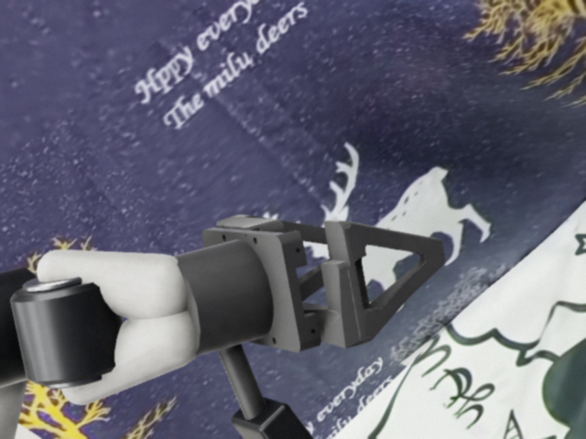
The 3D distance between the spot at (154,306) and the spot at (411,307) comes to 0.67 meters.
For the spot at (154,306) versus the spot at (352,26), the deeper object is the spot at (352,26).
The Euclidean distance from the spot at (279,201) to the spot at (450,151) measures 0.18 meters.
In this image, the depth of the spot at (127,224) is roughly 1.23 meters.
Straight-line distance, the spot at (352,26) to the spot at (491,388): 0.45 meters.
